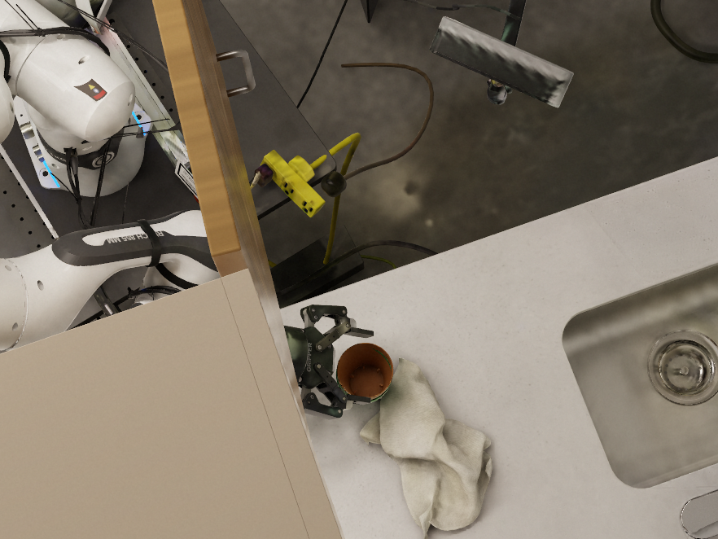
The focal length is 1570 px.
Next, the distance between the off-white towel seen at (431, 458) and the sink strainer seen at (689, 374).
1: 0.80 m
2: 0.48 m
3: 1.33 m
2
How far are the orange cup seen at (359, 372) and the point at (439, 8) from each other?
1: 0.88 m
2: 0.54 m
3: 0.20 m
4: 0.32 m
2
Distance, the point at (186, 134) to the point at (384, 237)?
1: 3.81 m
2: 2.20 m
2
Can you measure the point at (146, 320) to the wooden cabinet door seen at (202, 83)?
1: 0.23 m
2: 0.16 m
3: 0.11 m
2
